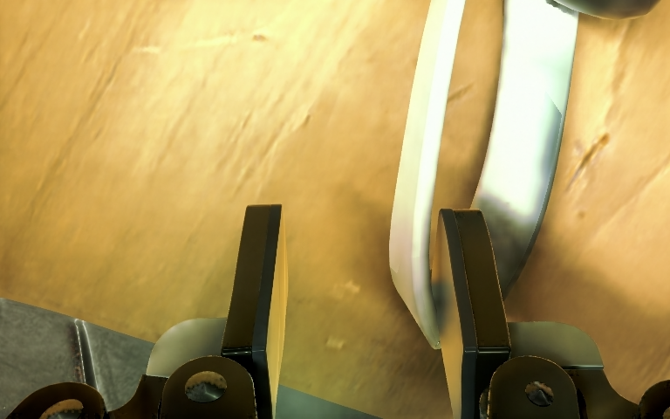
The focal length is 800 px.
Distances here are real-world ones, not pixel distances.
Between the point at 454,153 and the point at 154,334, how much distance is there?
0.089 m

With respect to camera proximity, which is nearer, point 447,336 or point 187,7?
point 447,336

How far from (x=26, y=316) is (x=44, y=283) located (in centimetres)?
1.0

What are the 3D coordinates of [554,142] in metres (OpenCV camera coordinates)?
(0.052, -0.016, 0.188)

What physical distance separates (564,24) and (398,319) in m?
0.083

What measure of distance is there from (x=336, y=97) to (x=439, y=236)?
0.212 feet

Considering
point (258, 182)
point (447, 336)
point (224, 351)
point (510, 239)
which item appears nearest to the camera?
point (224, 351)

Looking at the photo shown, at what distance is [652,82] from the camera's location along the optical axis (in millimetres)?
196

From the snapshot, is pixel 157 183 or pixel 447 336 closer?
pixel 447 336

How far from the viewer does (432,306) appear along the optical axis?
0.482 ft

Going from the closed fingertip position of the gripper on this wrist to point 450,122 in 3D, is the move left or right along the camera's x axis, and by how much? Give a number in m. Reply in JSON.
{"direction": "right", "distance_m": 0.023}

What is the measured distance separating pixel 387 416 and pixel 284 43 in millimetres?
99

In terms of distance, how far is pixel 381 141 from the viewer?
198 mm

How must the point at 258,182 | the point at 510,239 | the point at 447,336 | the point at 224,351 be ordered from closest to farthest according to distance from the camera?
the point at 224,351
the point at 447,336
the point at 510,239
the point at 258,182

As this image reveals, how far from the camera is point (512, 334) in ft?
0.403

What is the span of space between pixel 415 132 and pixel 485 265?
0.107 ft

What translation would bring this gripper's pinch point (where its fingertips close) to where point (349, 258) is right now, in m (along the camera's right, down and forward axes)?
(-0.002, 0.006, 0.052)

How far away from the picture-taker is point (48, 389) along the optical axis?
0.351 ft

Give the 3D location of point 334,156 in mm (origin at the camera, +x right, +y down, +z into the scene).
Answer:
(0, -13, 199)

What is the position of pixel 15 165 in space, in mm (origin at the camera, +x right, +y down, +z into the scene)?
(-80, -11, 200)

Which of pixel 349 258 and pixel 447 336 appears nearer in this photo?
pixel 447 336

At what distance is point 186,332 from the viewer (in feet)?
0.401

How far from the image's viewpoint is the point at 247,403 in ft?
0.348

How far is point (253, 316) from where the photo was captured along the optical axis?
4.72 inches

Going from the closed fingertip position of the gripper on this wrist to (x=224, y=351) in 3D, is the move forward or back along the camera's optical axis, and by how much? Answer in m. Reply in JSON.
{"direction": "back", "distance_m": 0.036}

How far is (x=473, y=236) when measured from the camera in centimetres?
13.6

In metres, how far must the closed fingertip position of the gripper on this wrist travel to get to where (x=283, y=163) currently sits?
0.054
